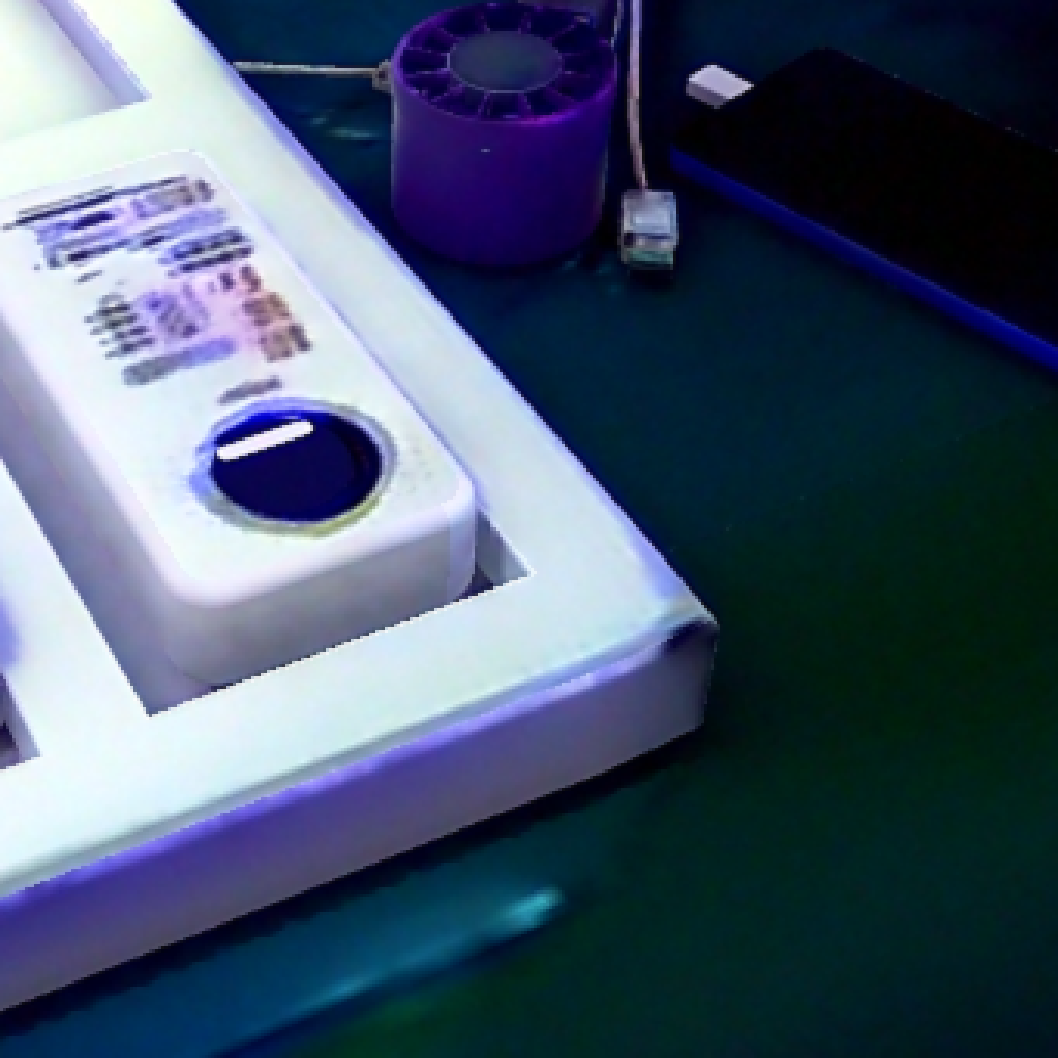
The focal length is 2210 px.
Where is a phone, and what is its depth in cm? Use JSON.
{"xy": [947, 175], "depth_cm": 59.5}
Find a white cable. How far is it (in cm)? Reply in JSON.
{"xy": [653, 252], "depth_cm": 57.7}
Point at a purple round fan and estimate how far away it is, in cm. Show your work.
Location: (522, 184)
Opposite edges: (390, 60), (617, 93)
Size in the image = √((617 - 390)² + (93 - 60)²) = 229 px
Real size ≈ 5.9 cm
Distance = focal length × real size / size in the image = 2210 × 5.9 / 229 = 56.9 cm
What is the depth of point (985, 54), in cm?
65.6
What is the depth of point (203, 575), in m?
0.442
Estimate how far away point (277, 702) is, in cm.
43.3
